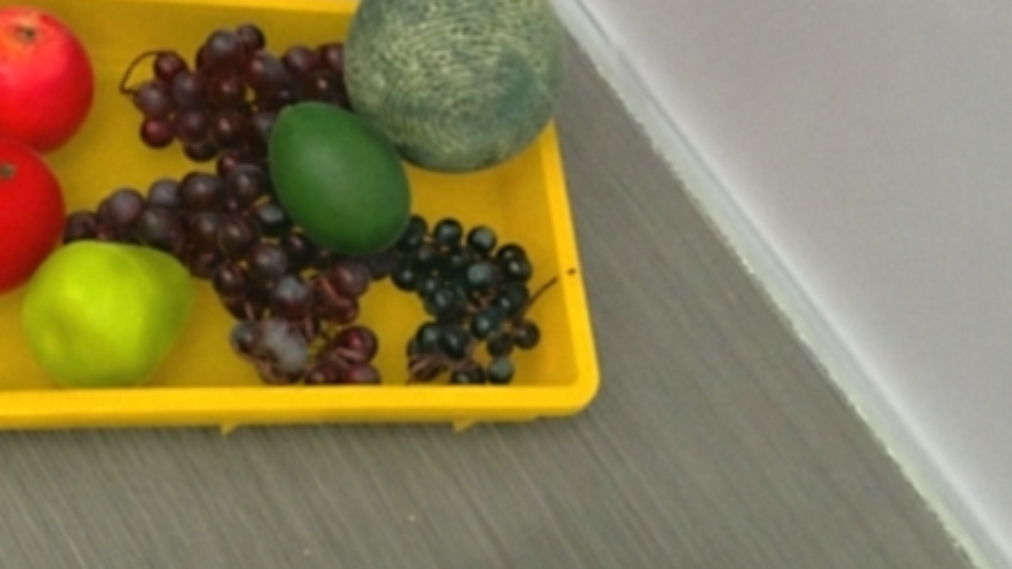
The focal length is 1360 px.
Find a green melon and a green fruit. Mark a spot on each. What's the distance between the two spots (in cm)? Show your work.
Green melon: pixel (439, 74), depth ≈ 69.0 cm
Green fruit: pixel (99, 326), depth ≈ 64.0 cm
Offset in the image plane ≈ 20.1 cm
Depth offset = 69.0 - 64.0 = 5.0 cm
Total distance = √(offset in the image plane² + depth offset²) = √(20.1² + 5.0²) = 20.7 cm
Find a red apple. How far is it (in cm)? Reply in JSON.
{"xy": [14, 86], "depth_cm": 68.8}
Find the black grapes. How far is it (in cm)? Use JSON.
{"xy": [476, 276], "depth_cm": 72.6}
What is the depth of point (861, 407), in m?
0.827
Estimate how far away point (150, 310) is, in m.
0.654
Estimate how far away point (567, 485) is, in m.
0.733
